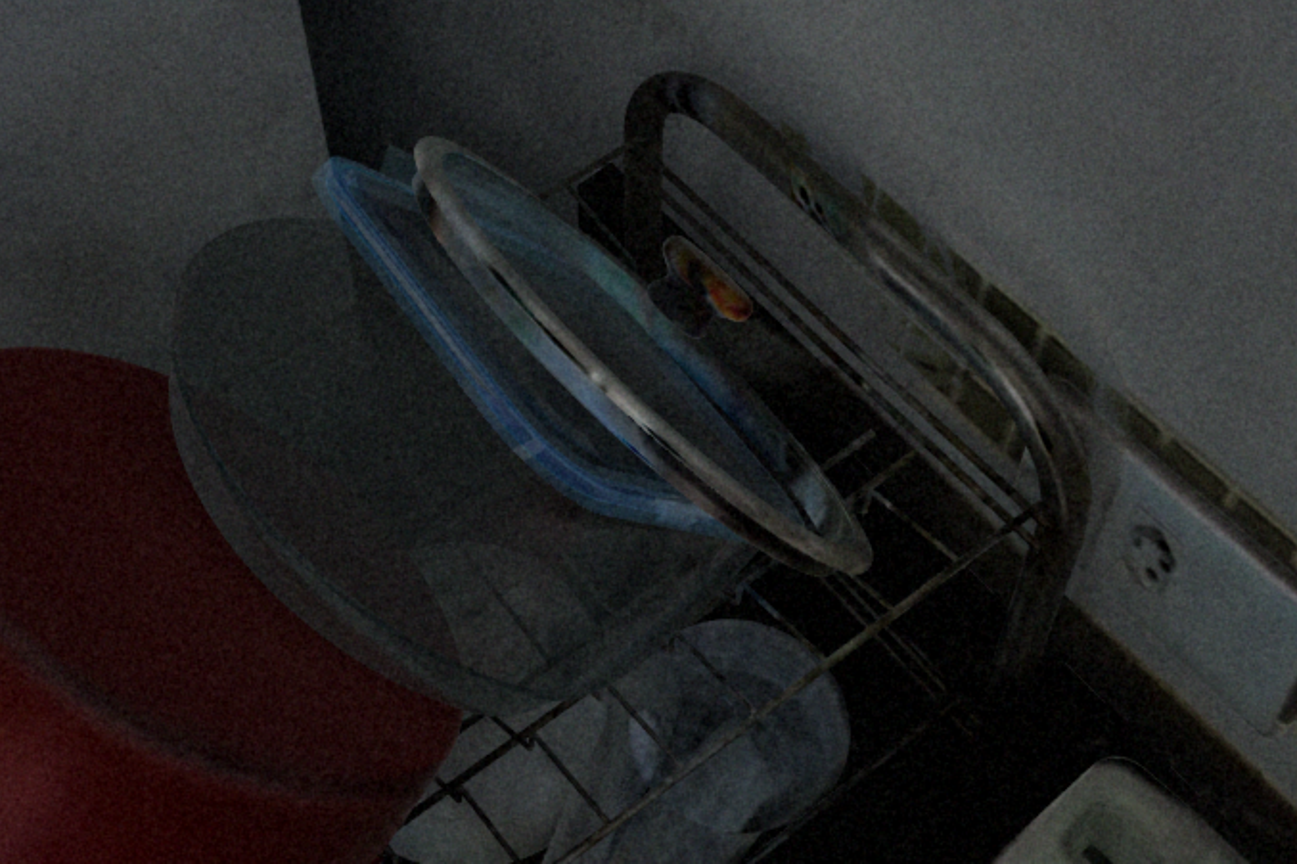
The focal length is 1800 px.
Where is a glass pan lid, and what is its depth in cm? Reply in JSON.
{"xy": [677, 424], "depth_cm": 51.3}
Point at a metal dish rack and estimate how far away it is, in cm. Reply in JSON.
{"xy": [790, 161], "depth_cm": 63.4}
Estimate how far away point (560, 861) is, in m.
0.536
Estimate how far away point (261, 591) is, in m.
0.515
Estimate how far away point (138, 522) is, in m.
0.509
